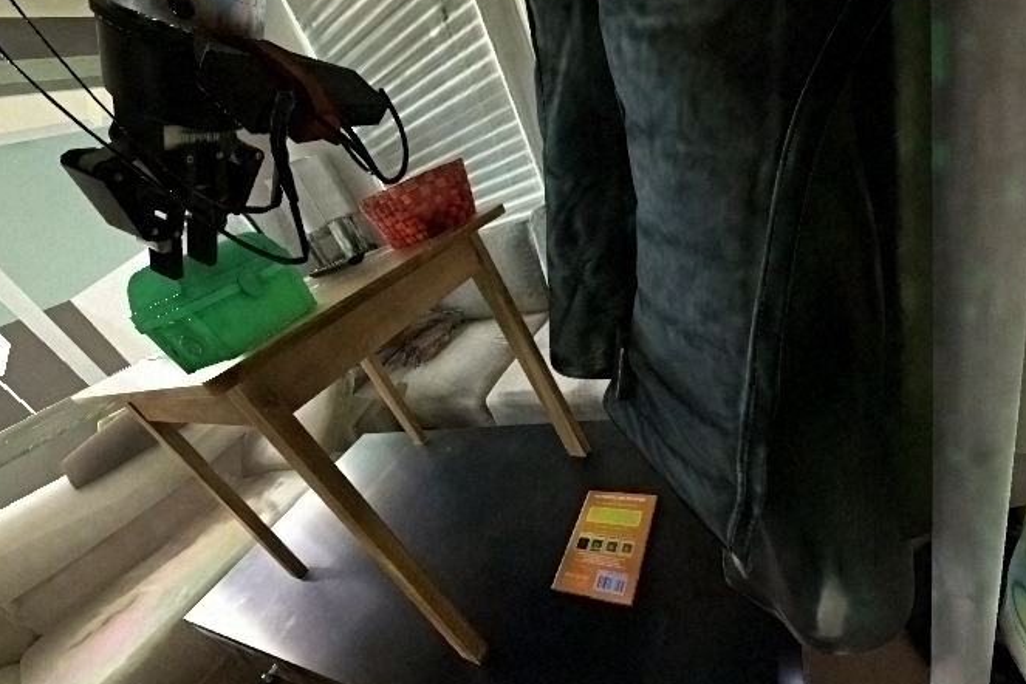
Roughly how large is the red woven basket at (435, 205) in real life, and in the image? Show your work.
Physical size ≈ 16.5 cm
Edge pixels: (377, 227), (470, 186)
Apparent size = √((470 − 377)² + (227 − 186)²) = 102 px
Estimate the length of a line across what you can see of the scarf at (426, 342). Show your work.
Physical size ≈ 37.0 cm
Edge pixels: (402, 365), (461, 311)
Apparent size = √((461 − 402)² + (365 − 311)²) = 80 px
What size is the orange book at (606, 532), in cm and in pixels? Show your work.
Physical size ≈ 19.1 cm
Edge pixels: (591, 598), (616, 492)
Apparent size = √((616 − 591)² + (598 − 492)²) = 109 px
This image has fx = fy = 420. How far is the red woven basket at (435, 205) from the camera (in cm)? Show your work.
Depth = focal length × physical size / apparent size = 420 × 16.5 / 102 = 67.9 cm
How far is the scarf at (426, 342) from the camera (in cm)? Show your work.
Depth = focal length × physical size / apparent size = 420 × 37.0 / 80 = 194.2 cm
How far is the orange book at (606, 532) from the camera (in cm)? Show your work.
Depth = focal length × physical size / apparent size = 420 × 19.1 / 109 = 73.6 cm
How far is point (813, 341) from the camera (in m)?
0.269
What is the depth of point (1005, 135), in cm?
18.5
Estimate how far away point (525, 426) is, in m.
1.091
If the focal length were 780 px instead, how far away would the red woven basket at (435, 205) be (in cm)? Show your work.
Depth = focal length × physical size / apparent size = 780 × 16.5 / 102 = 126.2 cm
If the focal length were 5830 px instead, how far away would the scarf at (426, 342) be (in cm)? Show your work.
Depth = focal length × physical size / apparent size = 5830 × 37.0 / 80 = 2696.4 cm
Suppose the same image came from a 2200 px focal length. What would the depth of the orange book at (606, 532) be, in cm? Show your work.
Depth = focal length × physical size / apparent size = 2200 × 19.1 / 109 = 385.5 cm
